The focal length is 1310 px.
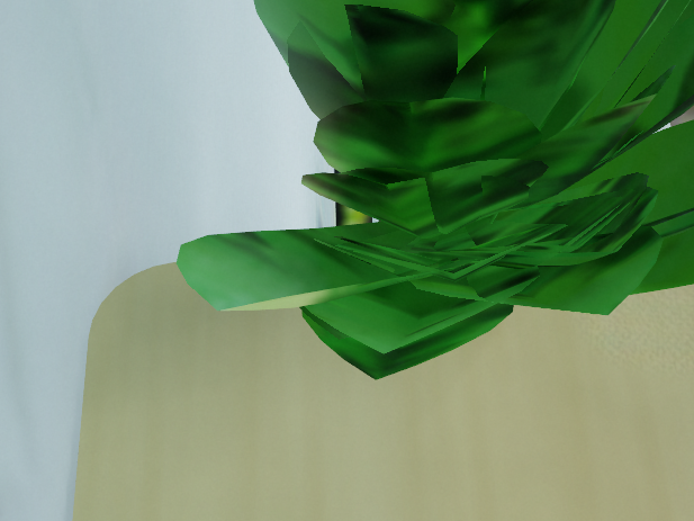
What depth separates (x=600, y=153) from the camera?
245mm

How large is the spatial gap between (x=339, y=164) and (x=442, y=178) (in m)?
0.05

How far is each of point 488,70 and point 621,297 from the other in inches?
2.35

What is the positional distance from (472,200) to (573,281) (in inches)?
0.95

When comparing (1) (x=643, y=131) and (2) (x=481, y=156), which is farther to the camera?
(1) (x=643, y=131)

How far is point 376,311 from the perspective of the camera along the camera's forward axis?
237 mm

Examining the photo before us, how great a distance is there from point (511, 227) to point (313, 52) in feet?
0.23

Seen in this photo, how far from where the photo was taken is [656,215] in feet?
0.91

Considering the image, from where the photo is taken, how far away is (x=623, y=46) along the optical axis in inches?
11.20

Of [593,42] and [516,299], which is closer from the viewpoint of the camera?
[516,299]

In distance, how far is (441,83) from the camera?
24.6 cm

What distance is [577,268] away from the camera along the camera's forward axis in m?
0.25

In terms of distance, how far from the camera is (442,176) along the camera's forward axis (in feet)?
0.72

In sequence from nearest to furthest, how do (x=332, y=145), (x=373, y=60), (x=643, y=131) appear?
(x=373, y=60)
(x=332, y=145)
(x=643, y=131)

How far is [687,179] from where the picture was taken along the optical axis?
0.27 metres

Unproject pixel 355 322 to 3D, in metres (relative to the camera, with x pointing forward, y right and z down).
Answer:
(0.213, 0.001, 0.010)

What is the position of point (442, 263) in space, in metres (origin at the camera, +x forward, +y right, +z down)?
(0.245, 0.018, 0.001)
